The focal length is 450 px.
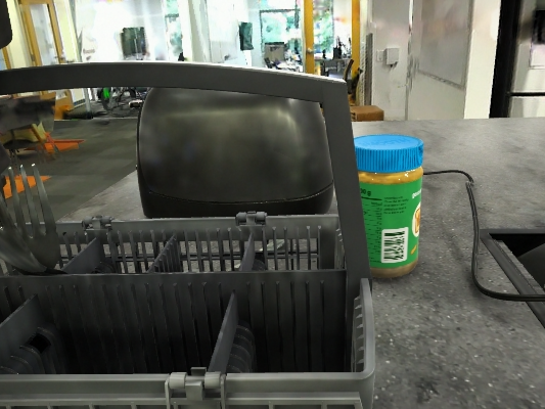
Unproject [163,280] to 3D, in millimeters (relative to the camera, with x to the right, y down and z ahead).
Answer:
(-53, 37, 221)

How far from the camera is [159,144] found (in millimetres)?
586

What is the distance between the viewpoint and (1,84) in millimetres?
187

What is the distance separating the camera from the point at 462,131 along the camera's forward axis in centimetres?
107.8

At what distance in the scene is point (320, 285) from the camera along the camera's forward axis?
215 millimetres

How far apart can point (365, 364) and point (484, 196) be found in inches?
22.28

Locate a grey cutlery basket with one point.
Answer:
(268, 329)

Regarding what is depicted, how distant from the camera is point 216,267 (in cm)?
48.5

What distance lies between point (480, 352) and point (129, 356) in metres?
0.248

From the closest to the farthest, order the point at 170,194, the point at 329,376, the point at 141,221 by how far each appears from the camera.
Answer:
the point at 329,376, the point at 141,221, the point at 170,194

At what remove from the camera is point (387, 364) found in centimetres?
32.4

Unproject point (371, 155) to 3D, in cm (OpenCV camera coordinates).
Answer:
(8.8, -4.3, 39.9)

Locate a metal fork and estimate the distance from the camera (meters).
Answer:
(4,246), 0.203 meters

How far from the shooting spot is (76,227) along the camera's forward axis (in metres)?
0.295

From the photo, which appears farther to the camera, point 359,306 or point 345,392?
point 359,306

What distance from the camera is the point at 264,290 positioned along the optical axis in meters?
0.218

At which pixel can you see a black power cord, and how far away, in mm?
[539, 298], 353 mm

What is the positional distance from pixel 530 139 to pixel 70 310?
1.004 metres

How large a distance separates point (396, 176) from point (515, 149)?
618 mm

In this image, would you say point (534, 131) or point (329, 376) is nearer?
point (329, 376)
